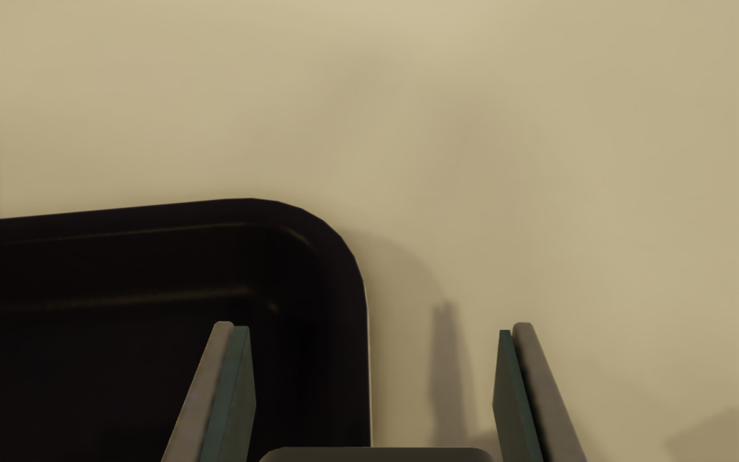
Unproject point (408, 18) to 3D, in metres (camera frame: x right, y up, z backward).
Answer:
(0.015, 0.083, -0.302)

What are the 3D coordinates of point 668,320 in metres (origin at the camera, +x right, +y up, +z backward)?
(0.082, -0.025, -0.214)

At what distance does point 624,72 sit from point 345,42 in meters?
0.103

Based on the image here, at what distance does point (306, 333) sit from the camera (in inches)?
8.37

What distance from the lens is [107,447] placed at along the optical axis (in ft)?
0.679

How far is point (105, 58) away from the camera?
308mm

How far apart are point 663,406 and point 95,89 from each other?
22.7 centimetres

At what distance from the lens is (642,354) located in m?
0.209

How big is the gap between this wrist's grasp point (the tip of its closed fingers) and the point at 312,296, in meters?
0.056

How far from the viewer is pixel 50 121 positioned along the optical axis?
28.9cm

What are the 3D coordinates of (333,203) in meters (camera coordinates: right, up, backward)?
(-0.012, 0.009, -0.252)

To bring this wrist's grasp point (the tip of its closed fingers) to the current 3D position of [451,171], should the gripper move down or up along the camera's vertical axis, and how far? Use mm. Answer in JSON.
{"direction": "up", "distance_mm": 48}

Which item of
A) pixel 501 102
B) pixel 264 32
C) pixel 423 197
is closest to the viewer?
pixel 423 197

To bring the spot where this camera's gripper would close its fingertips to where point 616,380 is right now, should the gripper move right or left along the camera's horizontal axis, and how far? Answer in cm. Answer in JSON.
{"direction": "right", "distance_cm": 6.4}

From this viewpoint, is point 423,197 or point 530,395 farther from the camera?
point 423,197

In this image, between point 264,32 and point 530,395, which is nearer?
point 530,395

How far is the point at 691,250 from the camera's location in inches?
8.94

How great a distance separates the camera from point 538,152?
0.837 feet

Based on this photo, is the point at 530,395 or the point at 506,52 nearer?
the point at 530,395

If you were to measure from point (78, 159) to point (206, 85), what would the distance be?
2.11 inches

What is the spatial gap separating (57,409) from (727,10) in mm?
263

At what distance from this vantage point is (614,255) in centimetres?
22.9

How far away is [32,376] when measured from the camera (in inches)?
8.75

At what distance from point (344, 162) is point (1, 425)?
0.130 m

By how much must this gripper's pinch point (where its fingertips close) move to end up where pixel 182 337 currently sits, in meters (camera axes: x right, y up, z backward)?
(-0.055, -0.003, -0.062)

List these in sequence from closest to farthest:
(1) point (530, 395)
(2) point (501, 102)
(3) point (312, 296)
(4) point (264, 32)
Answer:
(1) point (530, 395) → (3) point (312, 296) → (2) point (501, 102) → (4) point (264, 32)

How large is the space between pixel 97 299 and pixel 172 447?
118mm
